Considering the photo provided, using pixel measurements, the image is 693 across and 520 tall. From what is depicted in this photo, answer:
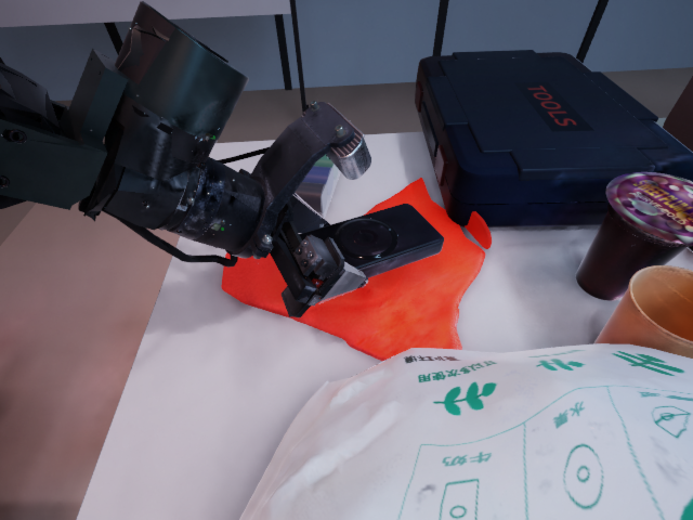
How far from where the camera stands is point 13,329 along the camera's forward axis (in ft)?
4.156

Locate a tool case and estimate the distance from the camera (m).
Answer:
[562,127], 0.445 m

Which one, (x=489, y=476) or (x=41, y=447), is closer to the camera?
(x=489, y=476)

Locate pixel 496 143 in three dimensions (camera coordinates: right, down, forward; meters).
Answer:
(0.175, -0.136, 0.423)

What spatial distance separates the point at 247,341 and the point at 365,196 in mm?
260

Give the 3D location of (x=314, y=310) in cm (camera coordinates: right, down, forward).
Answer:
(-3.2, 5.1, 36.8)

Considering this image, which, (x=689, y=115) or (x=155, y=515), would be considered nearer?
(x=155, y=515)

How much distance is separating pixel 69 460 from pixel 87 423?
98 mm

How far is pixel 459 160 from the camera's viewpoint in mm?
412

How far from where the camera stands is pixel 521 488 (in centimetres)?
15.2

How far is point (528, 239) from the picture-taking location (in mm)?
442

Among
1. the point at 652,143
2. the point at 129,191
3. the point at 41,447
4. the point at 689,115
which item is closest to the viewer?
the point at 129,191

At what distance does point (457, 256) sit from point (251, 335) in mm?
241

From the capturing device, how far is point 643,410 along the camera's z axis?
0.170 m

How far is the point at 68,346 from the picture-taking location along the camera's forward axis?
1217 millimetres

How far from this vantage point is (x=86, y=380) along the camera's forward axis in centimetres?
113.0

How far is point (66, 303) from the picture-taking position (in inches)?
52.74

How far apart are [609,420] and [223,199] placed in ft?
0.783
